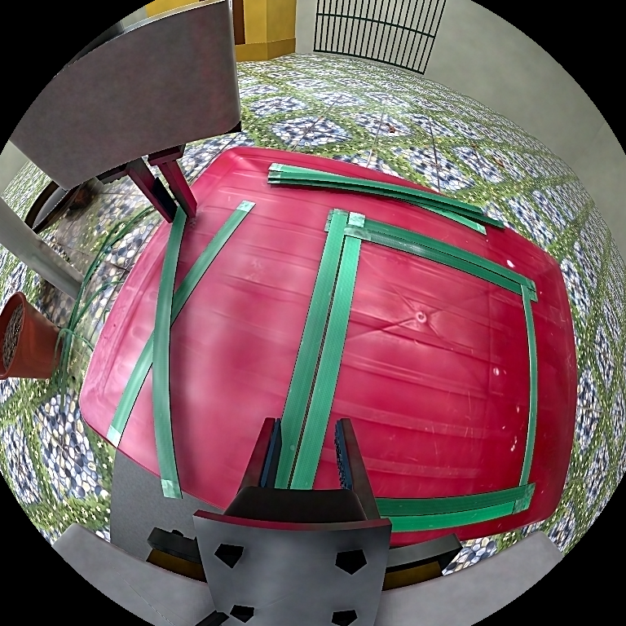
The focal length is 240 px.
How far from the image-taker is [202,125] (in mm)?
102

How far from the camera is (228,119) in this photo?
107 mm

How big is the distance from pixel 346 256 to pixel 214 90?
0.168m

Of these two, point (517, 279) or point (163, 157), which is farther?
point (517, 279)

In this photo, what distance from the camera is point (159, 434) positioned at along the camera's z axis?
0.132 meters

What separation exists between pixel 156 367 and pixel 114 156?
15.4 centimetres

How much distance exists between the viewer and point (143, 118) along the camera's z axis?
0.080m

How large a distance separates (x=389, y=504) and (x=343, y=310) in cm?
16.0

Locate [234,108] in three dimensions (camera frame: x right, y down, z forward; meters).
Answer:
(-0.047, -0.123, 0.103)

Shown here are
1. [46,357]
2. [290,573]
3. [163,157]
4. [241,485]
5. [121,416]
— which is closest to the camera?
[290,573]

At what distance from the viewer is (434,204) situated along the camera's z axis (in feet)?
0.804

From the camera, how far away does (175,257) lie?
0.617ft

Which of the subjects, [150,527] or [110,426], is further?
[150,527]

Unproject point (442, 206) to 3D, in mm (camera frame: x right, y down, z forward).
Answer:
(157, -129, 245)

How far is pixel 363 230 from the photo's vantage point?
0.222 meters

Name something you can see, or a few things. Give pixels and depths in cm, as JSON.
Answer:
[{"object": "green strip", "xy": [165, 325], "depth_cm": 16.4}, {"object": "reddish-brown container", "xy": [43, 332], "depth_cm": 47.1}, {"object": "grey post", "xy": [73, 280], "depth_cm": 60.4}]

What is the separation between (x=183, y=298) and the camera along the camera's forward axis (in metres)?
0.187

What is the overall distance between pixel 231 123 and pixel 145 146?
2.29 inches
